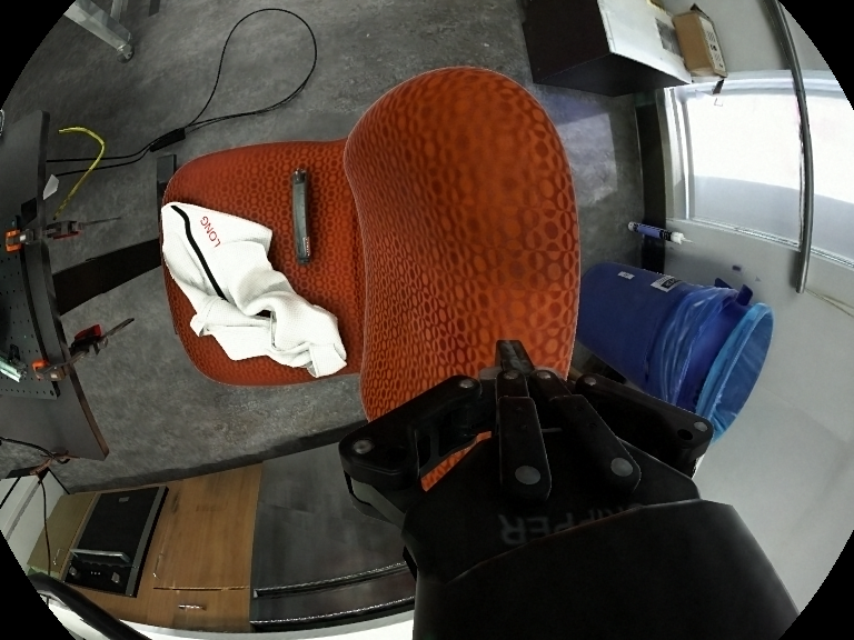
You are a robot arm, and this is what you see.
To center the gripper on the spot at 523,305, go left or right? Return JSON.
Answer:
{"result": "right"}
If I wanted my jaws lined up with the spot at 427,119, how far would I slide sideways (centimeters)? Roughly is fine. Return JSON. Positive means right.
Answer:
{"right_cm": -5}
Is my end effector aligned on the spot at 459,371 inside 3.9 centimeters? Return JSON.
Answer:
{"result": false}
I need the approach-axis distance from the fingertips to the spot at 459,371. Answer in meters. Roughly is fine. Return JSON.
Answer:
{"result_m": 0.11}
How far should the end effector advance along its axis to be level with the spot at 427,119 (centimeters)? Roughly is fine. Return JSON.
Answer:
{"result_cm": 10}
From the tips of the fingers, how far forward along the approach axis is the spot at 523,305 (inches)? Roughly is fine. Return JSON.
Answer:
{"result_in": 3}
